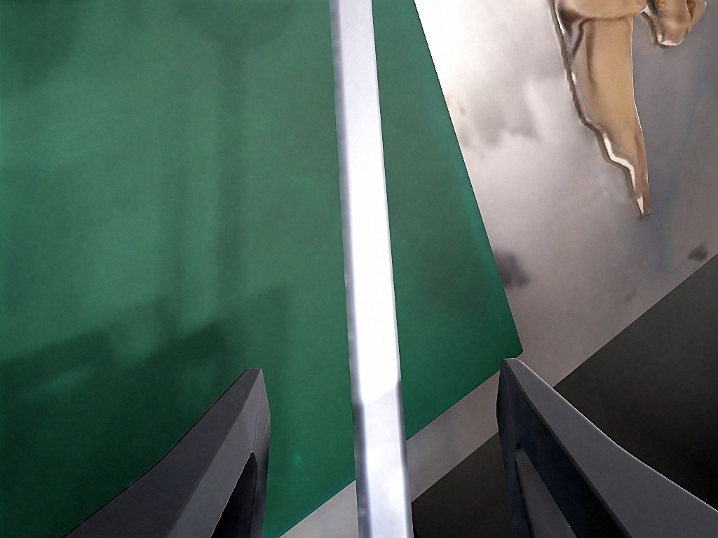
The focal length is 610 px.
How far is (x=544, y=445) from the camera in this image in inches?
3.32

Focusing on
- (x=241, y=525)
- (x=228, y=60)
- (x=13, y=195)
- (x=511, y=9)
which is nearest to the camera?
(x=241, y=525)

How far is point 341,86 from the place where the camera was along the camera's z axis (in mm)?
120

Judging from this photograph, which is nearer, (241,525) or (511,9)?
(241,525)

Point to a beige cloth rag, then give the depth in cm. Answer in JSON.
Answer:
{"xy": [604, 71], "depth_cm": 34.1}

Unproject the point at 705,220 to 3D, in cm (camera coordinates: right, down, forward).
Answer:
(24.1, -3.4, 42.3)

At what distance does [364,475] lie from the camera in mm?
112

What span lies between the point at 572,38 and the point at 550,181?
0.253 ft

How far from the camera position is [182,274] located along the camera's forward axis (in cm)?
22.8

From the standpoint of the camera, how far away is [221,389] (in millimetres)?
242

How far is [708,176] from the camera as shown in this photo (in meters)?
0.418

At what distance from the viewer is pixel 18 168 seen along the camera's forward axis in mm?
197

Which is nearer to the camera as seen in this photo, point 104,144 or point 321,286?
point 104,144

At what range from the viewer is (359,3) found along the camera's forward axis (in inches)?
4.84

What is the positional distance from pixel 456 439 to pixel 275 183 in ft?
0.587

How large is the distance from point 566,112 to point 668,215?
0.119m

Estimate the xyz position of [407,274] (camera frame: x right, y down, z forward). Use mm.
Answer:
(22, 2, 280)

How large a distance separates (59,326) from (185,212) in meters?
0.059
